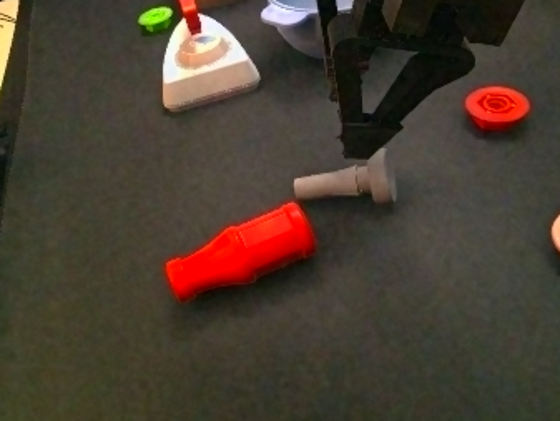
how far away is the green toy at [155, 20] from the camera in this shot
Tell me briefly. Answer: Approximately 47.0 cm.
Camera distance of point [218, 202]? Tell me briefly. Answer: Depth: 30.1 cm.
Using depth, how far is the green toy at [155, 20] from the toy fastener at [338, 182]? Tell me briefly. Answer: Best guess: 31.3 cm.
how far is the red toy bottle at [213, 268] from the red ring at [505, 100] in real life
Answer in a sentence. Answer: I'd say 21.1 cm.
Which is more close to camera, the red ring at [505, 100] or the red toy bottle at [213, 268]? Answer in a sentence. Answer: The nearer one is the red toy bottle.
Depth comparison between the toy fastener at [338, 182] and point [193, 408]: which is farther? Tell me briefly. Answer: The toy fastener at [338, 182], I'd say.
